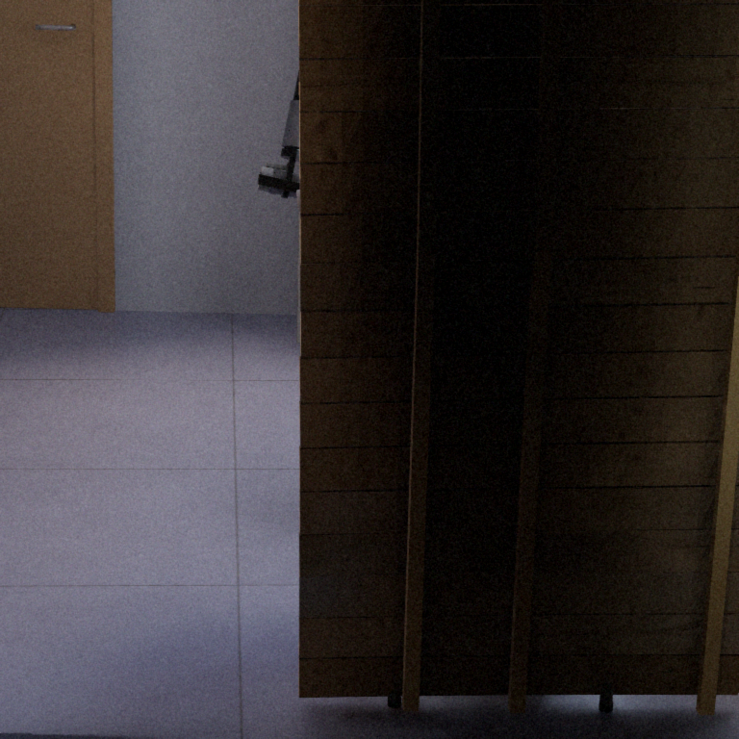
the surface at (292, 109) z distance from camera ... 4.91 m
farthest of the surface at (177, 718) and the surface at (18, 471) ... The surface at (18, 471)
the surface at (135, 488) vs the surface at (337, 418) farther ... The surface at (135, 488)
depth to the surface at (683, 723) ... 4.24 m
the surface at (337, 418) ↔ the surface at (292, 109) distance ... 1.18 m
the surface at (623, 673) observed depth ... 4.26 m
